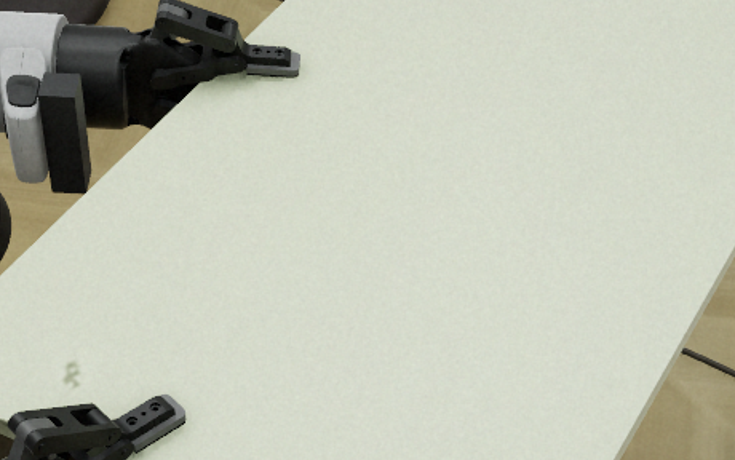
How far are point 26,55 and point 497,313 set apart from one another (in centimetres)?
39.4

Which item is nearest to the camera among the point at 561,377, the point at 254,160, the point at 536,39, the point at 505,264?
the point at 561,377

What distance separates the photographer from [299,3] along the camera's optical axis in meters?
1.170

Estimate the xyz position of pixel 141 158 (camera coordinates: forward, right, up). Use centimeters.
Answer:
(103.5, -15.4, 4.8)

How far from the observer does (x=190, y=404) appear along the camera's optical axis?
2.853ft

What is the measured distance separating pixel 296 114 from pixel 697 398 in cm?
95.9

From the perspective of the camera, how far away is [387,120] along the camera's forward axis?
1.062 metres

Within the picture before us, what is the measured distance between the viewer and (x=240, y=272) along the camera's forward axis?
0.951 metres

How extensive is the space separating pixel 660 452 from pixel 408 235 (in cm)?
92.4

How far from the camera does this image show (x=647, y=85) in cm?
108.8

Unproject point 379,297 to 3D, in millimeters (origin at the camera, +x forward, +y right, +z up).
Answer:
(933, 7, -42)

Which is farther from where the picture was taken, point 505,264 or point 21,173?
point 21,173

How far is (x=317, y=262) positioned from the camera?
3.139 ft

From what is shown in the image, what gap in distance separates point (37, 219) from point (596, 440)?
4.635 ft

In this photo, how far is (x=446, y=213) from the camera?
3.248 feet

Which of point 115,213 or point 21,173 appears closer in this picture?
point 115,213

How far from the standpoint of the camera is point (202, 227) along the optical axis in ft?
3.223
